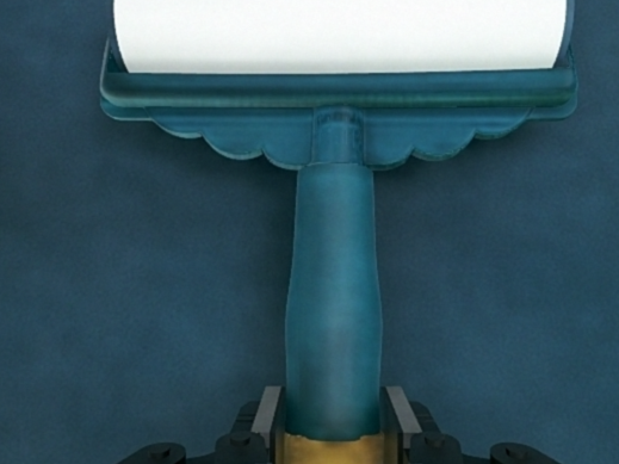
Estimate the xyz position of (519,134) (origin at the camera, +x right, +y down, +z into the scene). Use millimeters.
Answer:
(88, -41, 207)

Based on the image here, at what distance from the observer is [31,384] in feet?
0.675

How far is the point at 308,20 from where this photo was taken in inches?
6.66

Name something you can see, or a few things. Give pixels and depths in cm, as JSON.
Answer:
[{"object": "lint roller", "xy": [260, 72], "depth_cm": 18.2}]

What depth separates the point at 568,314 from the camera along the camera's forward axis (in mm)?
199

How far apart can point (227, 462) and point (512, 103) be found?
0.143 metres

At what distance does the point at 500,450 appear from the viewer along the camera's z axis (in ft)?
0.393

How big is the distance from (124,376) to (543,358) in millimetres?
166

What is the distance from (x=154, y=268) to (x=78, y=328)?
0.038 meters

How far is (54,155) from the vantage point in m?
0.215

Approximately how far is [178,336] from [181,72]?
103mm

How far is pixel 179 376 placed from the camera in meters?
0.204

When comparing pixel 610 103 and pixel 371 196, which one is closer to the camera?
pixel 371 196

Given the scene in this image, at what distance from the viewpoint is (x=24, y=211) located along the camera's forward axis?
213 mm

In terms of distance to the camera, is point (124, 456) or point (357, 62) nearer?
point (357, 62)

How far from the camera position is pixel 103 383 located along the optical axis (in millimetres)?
205

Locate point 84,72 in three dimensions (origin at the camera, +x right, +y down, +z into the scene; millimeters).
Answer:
(-98, -69, 218)

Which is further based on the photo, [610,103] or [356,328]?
[610,103]
